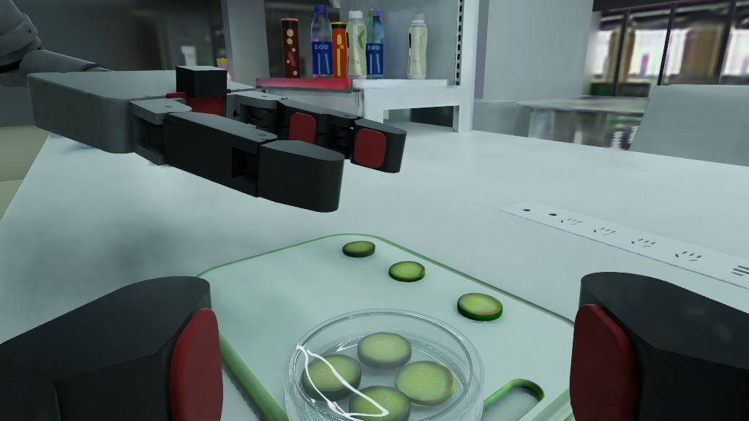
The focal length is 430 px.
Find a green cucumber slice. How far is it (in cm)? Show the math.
Location: (478, 311)
Opposite edges: (457, 304), (502, 309)
Apparent size = sqrt((502 - 457)**2 + (309 - 304)**2) = 45 px
True size ~ 3.2 cm
Distance = focal length * true size / apparent size = 430 * 3.2 / 45 = 30.6 cm
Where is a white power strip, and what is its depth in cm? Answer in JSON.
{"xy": [575, 224], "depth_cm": 51.6}
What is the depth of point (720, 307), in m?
0.102
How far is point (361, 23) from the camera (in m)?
1.162
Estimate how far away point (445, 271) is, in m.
0.383
